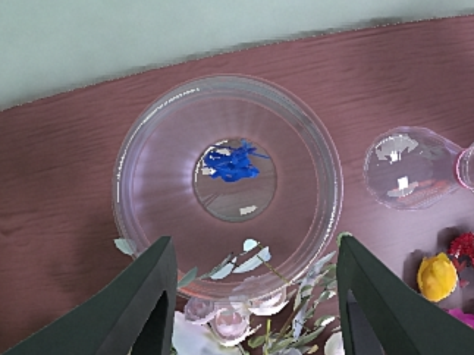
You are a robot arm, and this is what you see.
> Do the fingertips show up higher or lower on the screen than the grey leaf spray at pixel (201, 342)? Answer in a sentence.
The fingertips are higher in the image.
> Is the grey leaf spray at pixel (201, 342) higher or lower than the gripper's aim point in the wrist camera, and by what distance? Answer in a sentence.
Nudge it 4.3 inches down.
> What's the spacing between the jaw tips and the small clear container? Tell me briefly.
approx 7.2 inches
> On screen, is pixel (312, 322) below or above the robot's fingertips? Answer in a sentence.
In the 2D image, pixel (312, 322) is below the robot's fingertips.
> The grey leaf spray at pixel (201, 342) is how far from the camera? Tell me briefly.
About 7.9 inches.
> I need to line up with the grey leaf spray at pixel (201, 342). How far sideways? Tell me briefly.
Should be 1.1 inches to the left.
